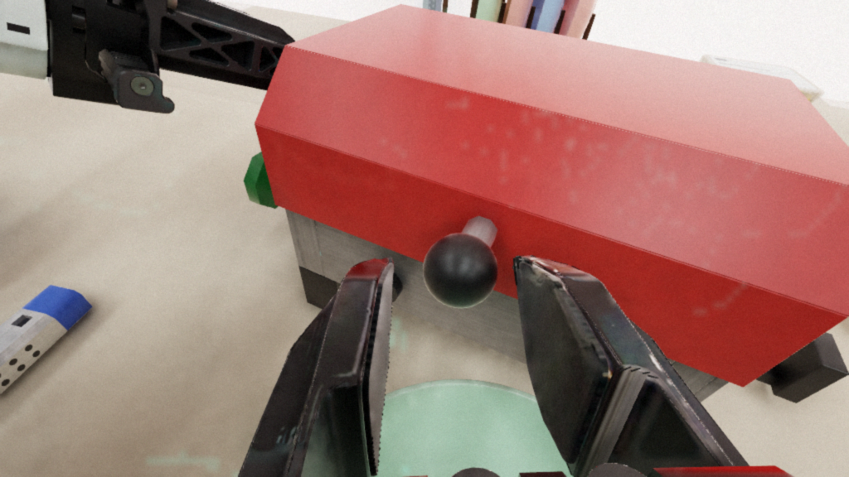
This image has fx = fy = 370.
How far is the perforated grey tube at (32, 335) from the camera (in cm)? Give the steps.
Physical span ≈ 2.3 cm
Edge pixels: (13, 314), (46, 350)
Span in pixels = √((46 - 13)² + (350 - 314)²) = 49 px
Depth = focal length · physical span / span in pixels = 370 · 2.3 / 49 = 17.4 cm
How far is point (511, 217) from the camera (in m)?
0.114
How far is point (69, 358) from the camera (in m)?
0.187
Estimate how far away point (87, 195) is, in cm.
27.9
